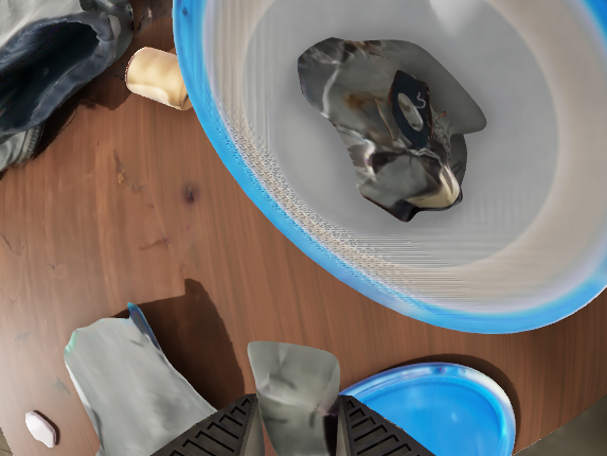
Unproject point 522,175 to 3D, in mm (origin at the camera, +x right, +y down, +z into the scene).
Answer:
(116, -27, 143)

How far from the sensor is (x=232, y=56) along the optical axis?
102 mm

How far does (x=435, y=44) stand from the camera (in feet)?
0.58

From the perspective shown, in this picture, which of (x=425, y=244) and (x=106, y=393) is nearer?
(x=425, y=244)

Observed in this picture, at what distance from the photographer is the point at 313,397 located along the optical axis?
0.09 metres

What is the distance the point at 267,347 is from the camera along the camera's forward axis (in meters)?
0.09

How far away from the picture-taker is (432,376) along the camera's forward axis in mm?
194

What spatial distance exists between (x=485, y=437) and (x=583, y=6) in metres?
0.29

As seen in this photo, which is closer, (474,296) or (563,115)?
(474,296)

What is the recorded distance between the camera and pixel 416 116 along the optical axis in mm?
167

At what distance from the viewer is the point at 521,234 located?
0.389 ft

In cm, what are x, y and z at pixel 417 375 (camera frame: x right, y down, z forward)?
(7.4, 9.6, 18.8)

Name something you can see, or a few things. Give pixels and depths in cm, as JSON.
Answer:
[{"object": "dark fabric scrap", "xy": [399, 86], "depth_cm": 17.1}, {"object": "pointed grey fabric scrap", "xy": [293, 413], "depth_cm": 8.6}]

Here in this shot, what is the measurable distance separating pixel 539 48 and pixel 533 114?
1.46 inches

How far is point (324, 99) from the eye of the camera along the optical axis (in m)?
0.19

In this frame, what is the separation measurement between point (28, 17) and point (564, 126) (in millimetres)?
322

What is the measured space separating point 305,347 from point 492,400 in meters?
0.20

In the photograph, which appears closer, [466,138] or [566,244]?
[566,244]
